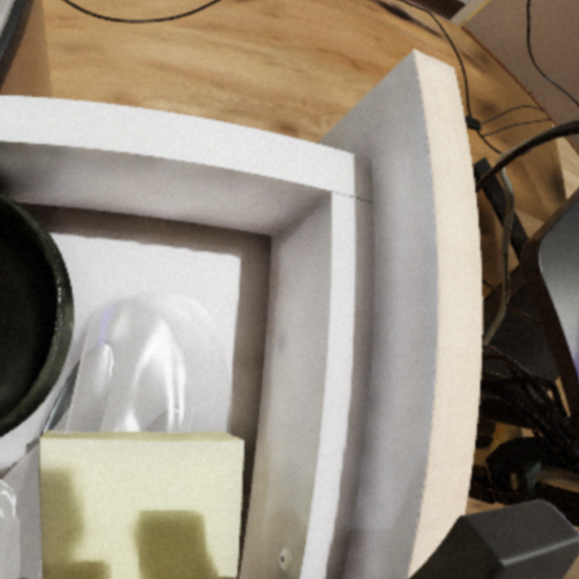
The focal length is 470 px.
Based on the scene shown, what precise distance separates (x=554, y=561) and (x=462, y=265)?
86 millimetres

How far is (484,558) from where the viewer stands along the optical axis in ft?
0.162

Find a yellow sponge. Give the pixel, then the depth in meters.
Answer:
(158,516), 0.132 meters

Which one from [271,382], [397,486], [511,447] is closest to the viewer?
[397,486]

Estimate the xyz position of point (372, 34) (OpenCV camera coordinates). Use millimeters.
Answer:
(290, -763, 1271)

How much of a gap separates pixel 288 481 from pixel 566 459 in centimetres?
24.8

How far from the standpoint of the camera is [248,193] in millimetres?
153

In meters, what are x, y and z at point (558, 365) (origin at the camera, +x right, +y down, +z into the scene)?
(0.177, 0.041, 0.269)

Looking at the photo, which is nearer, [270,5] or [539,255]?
[539,255]

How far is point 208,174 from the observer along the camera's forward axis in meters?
0.139

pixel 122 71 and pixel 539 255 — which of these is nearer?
pixel 539 255

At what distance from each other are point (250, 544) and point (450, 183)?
14.7 centimetres

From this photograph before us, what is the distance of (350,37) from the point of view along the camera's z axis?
123.0cm

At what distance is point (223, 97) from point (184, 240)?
0.952 meters

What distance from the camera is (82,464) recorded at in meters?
0.126

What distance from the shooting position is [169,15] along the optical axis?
40.10 inches

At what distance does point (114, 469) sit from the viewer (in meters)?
0.129

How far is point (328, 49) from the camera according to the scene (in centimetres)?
118.6
